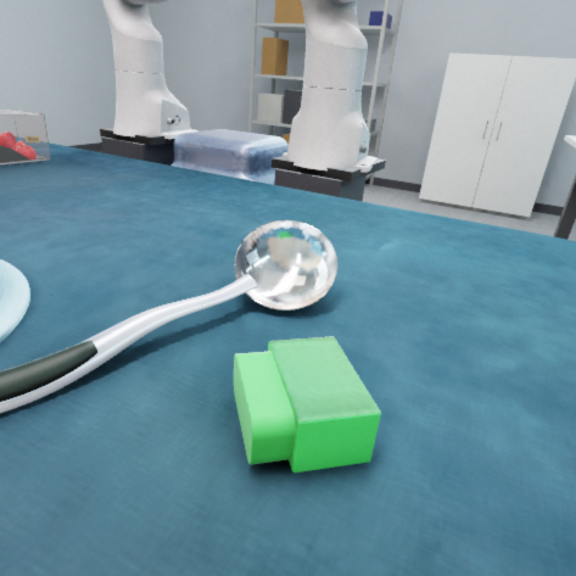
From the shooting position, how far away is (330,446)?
0.186m

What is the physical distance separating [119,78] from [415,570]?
1090 mm

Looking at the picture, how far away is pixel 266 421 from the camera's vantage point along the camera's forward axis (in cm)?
17.8

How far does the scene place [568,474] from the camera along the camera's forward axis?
20.2 cm

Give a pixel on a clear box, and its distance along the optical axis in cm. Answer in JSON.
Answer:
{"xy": [6, 143], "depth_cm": 67.5}

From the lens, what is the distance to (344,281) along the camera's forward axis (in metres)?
0.377

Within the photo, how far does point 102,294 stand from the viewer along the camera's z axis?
32.2 centimetres

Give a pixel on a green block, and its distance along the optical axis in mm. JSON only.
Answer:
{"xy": [324, 397], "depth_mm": 190}

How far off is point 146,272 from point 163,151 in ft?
2.557

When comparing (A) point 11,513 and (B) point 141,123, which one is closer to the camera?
(A) point 11,513

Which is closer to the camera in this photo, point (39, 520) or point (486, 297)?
point (39, 520)

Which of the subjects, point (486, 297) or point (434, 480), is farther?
point (486, 297)

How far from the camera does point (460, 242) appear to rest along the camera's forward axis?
0.501m

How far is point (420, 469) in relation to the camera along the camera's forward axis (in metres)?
0.197

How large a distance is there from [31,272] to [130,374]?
171 millimetres

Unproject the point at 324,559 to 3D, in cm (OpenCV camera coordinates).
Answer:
(1.3, 9.8, 15.7)

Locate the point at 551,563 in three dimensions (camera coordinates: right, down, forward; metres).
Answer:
(0.098, 0.103, 0.163)

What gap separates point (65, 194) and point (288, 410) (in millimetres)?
507

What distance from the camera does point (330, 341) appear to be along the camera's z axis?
23.1 cm
